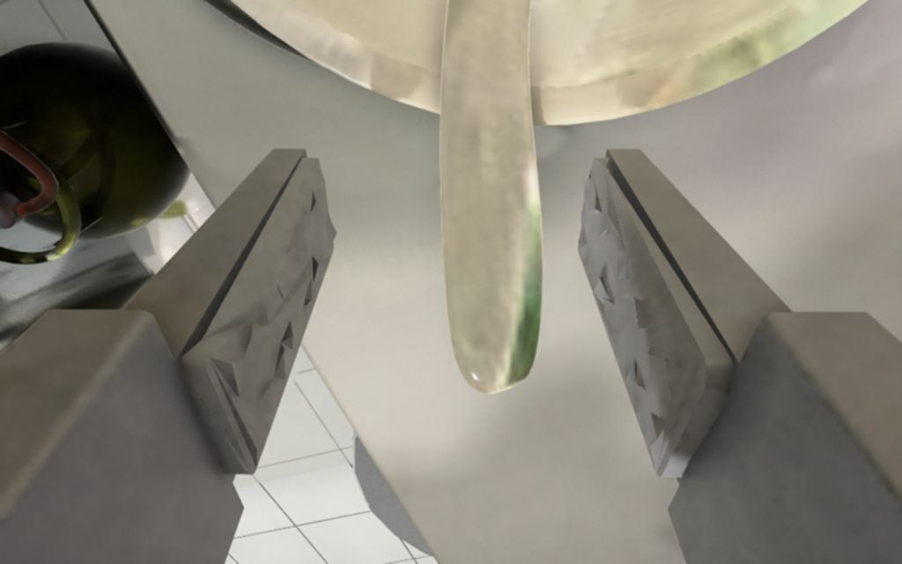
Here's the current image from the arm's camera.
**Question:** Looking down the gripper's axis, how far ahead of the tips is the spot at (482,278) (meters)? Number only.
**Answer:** 0.009

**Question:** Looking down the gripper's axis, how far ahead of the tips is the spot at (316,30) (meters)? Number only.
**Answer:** 0.032

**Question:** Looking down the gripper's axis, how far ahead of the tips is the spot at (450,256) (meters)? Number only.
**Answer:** 0.012

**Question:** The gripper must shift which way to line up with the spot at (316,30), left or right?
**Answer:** left

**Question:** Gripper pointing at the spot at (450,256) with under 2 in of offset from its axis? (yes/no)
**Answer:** Yes

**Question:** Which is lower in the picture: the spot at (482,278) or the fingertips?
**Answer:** The spot at (482,278)

